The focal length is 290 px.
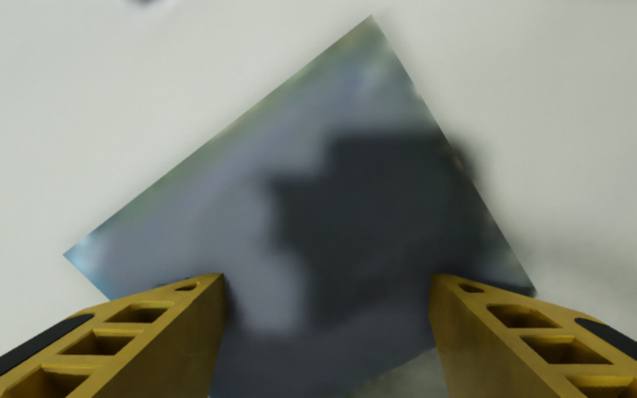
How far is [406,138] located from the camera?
8.1 cm

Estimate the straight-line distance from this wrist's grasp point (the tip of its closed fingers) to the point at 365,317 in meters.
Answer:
0.02

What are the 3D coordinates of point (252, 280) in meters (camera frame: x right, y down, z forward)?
(-0.021, 0.027, 0.094)

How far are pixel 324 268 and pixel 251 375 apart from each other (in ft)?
0.17

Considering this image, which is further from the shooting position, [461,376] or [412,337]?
[412,337]

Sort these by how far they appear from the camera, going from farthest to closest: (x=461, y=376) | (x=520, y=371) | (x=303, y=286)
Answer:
(x=303, y=286), (x=461, y=376), (x=520, y=371)

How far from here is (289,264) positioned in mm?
92

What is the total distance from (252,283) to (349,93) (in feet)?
0.21

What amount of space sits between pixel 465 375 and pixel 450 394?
0.01 m

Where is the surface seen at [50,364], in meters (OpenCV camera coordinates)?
(-0.048, 0.029, 0.052)

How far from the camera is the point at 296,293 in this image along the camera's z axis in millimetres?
95

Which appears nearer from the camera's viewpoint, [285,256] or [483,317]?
[483,317]

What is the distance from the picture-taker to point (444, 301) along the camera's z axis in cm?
8.2

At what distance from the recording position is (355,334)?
9.9 centimetres

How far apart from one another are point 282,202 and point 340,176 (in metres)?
0.02

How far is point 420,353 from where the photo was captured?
10.0 centimetres

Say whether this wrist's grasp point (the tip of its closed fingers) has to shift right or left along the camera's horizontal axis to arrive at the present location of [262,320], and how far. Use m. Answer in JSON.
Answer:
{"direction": "left", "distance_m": 0.021}

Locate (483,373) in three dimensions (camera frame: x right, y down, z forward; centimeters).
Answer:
(3.6, 3.8, 6.4)

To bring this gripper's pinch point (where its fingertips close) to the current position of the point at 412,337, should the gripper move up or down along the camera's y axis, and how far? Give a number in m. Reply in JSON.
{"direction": "down", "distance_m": 0.018}

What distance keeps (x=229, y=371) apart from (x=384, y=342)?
0.185 ft

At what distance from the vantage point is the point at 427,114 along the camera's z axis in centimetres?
7.9

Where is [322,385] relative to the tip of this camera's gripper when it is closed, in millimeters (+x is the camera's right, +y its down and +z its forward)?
(-1, 39, 9)

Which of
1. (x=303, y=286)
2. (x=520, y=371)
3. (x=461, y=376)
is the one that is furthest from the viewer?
(x=303, y=286)

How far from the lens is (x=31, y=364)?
0.169 feet

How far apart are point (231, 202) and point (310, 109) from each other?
36 mm

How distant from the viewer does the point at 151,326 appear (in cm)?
6.3

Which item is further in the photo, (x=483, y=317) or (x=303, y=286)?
(x=303, y=286)
